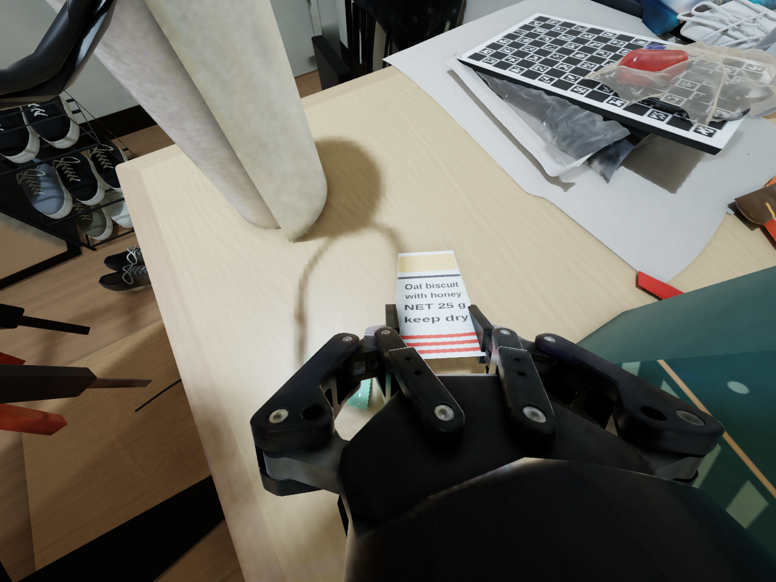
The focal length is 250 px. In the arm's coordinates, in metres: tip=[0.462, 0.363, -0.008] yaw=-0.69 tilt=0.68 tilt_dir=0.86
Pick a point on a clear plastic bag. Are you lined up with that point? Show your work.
Clear plastic bag: at (733, 72)
Spot straight below the gripper: (417, 331)
Offset right in the picture: about 0.303 m
Offset up in the picture: about 0.237 m
Picture right, in the arm's axes = (cos(yaw), sin(yaw)) = (cos(-0.69), sin(-0.69)) = (0.771, -0.637)
Picture up, in the arm's axes = (-sin(yaw), cos(yaw)) = (0.637, 0.771)
Move = offset right * picture right + offset up * picture up = 0.303 * (0.771, -0.637) + 0.237 * (0.637, 0.771) = (0.385, -0.010) m
Goal = tip + move = (0.462, 0.363) + (0.385, -0.010) = (0.847, 0.353) m
Distance to move = sqrt(0.385^2 + (-0.010)^2) = 0.385 m
Lined up (within 0.02 m)? 0.385 >= 0.02, so no
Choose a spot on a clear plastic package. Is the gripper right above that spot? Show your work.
Clear plastic package: at (570, 137)
Spot straight below the gripper: (417, 331)
Offset right in the picture: about 0.167 m
Offset up in the picture: about 0.203 m
Picture right, in the arm's axes = (cos(yaw), sin(yaw)) = (cos(-0.69), sin(-0.69)) = (0.771, -0.637)
Picture up, in the arm's axes = (-sin(yaw), cos(yaw)) = (0.637, 0.771)
Move = offset right * picture right + offset up * picture up = 0.167 * (0.771, -0.637) + 0.203 * (0.637, 0.771) = (0.258, 0.050) m
Goal = tip + move = (0.462, 0.363) + (0.258, 0.050) = (0.720, 0.413) m
Distance to move = sqrt(0.258^2 + 0.050^2) = 0.263 m
Lined up (within 0.02 m)? 0.263 >= 0.02, so no
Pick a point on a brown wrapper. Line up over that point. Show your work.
Brown wrapper: at (758, 213)
Spot straight below the gripper: (417, 331)
Offset right in the picture: about 0.363 m
Offset up in the picture: about 0.124 m
Picture right, in the arm's axes = (cos(yaw), sin(yaw)) = (cos(-0.69), sin(-0.69)) = (0.771, -0.637)
Picture up, in the arm's axes = (-sin(yaw), cos(yaw)) = (0.637, 0.771)
Move = offset right * picture right + offset up * picture up = 0.363 * (0.771, -0.637) + 0.124 * (0.637, 0.771) = (0.359, -0.136) m
Goal = tip + move = (0.462, 0.363) + (0.359, -0.136) = (0.821, 0.227) m
Distance to move = sqrt(0.359^2 + (-0.136)^2) = 0.384 m
Lined up before the move (within 0.02 m)? 0.384 >= 0.02, so no
